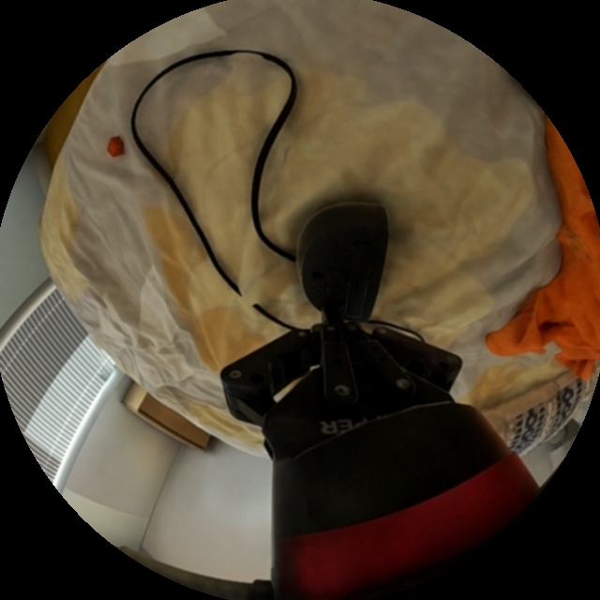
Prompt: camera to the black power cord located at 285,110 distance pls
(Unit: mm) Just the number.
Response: 88

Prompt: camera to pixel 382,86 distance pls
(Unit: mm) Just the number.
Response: 75

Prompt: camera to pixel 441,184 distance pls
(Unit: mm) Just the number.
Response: 112

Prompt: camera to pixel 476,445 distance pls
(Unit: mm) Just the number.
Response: 25

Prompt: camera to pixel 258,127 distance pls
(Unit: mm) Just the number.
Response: 115

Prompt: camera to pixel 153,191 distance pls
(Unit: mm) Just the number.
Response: 146

